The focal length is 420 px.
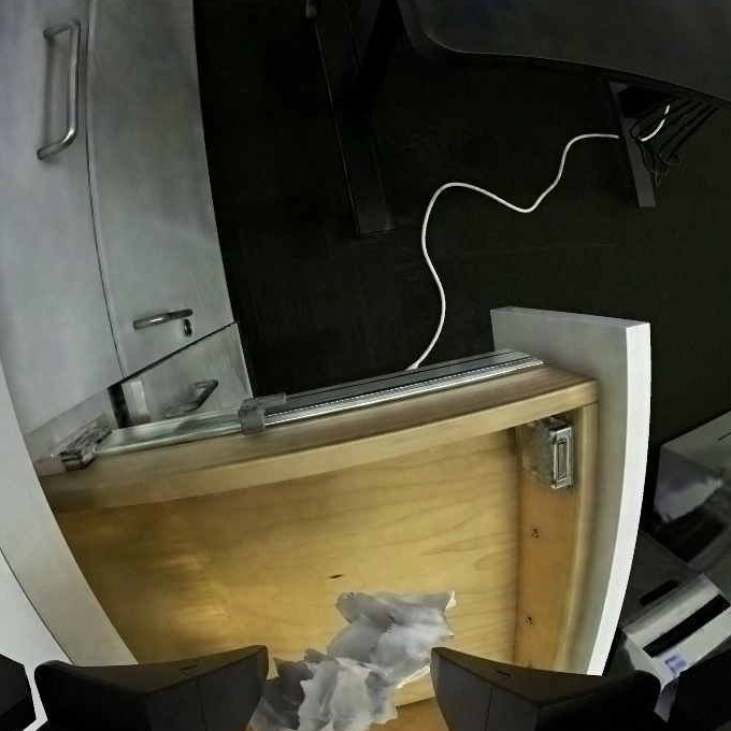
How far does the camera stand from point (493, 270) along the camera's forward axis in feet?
3.217

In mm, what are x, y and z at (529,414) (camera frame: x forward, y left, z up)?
(196, -82, -24)

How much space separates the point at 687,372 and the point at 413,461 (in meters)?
1.401

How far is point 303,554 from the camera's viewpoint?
282mm

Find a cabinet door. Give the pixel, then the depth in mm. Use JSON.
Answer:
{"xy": [124, 70], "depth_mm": 307}

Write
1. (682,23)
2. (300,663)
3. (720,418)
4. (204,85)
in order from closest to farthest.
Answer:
1. (300,663)
2. (682,23)
3. (204,85)
4. (720,418)

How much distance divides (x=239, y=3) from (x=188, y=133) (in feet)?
1.821

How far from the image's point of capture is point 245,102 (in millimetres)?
816

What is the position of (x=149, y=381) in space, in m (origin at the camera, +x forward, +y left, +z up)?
(0.323, 0.184, -0.013)

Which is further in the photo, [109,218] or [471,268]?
[471,268]

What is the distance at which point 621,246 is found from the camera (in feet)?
3.370

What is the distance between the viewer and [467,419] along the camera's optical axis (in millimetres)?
191

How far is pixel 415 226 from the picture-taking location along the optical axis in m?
0.933

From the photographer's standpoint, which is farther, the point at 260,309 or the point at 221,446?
the point at 260,309

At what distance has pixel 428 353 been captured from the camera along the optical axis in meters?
0.993

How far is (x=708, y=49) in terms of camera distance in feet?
0.580

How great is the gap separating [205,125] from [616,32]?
35.71 inches

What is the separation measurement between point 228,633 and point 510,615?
0.256 metres
